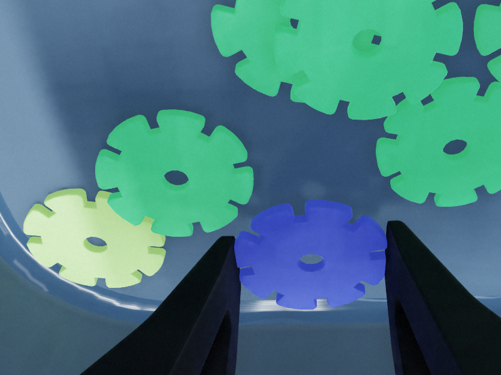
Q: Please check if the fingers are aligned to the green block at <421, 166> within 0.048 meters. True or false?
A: true
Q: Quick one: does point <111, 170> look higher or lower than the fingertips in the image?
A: higher
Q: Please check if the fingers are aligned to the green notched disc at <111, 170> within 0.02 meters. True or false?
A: false
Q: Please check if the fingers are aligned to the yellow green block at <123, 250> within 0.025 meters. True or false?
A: false
